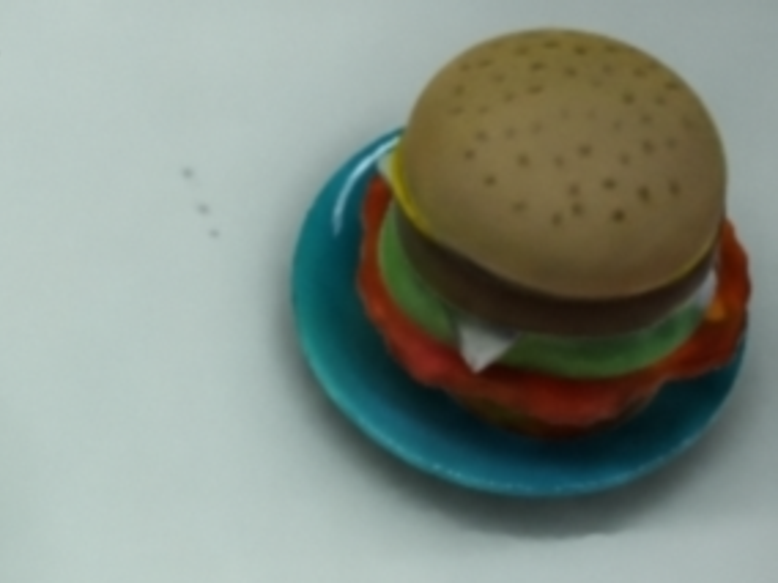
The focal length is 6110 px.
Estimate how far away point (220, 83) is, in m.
1.344
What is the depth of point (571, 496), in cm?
129.5
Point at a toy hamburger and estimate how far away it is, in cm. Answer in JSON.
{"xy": [508, 149], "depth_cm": 125.2}
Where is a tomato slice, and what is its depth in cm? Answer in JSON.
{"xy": [415, 359], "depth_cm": 127.7}
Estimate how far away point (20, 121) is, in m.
1.336
